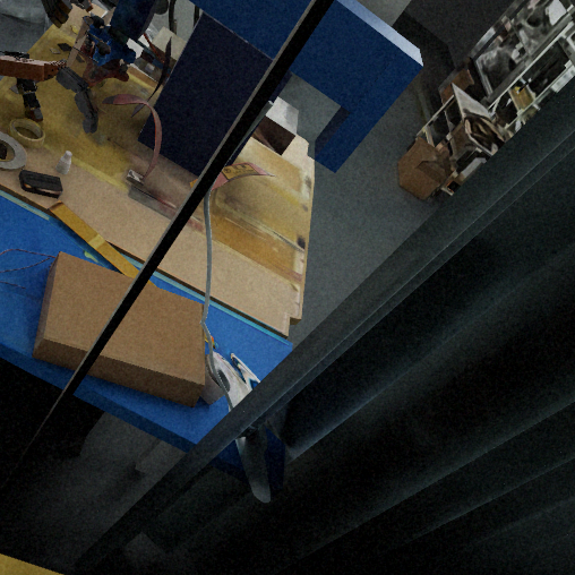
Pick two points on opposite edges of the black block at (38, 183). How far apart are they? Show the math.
Real size ≈ 10.6 cm
Opposite edges: (19, 179), (63, 189)
Apparent size = √((63 − 19)² + (189 − 179)²) = 45 px
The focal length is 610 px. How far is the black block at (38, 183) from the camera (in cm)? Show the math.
Depth = focal length × real size / apparent size = 610 × 10.6 / 45 = 143.7 cm
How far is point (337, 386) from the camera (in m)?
1.34
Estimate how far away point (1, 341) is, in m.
1.24
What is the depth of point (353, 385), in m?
1.32
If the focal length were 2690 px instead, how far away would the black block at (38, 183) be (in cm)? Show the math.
Depth = focal length × real size / apparent size = 2690 × 10.6 / 45 = 633.6 cm
